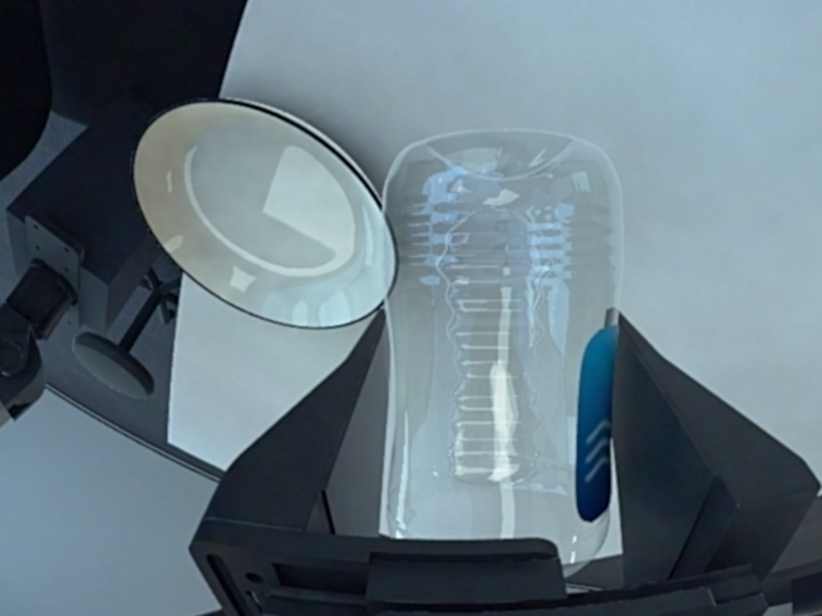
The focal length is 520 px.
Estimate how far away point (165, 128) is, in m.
0.257
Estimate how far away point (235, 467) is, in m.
0.083
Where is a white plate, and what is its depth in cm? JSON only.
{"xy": [250, 246], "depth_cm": 34.1}
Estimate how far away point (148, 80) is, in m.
0.508
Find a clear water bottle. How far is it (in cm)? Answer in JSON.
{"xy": [507, 227], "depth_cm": 10.5}
